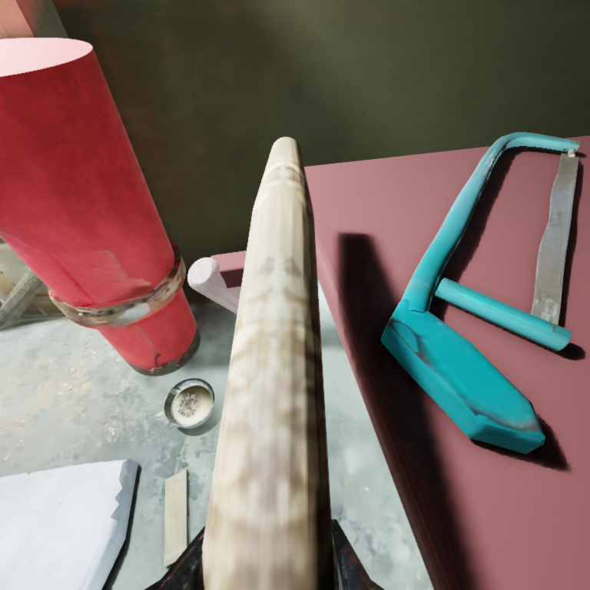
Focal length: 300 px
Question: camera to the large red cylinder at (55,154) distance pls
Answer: Its depth is about 311mm.

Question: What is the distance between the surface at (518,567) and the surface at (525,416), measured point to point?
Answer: Approximately 71mm.

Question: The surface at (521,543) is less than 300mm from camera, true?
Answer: yes

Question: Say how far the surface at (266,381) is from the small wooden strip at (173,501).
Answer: Estimated: 556mm.

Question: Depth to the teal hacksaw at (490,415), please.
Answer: Around 167mm.

